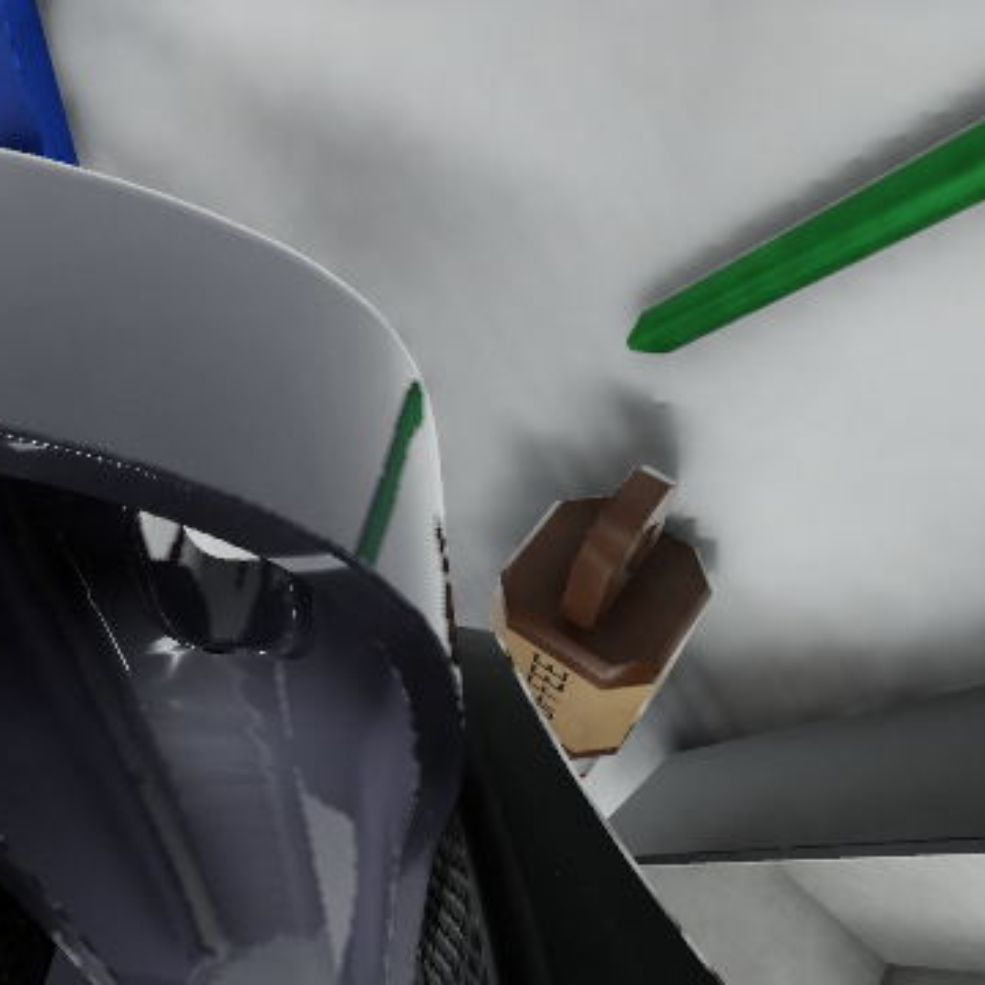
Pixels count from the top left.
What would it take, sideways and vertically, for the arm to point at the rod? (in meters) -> right: 0.084 / up: 0.030
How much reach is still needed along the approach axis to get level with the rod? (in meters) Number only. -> 0.063
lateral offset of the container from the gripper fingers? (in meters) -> right: 0.061
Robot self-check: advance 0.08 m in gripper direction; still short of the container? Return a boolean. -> true
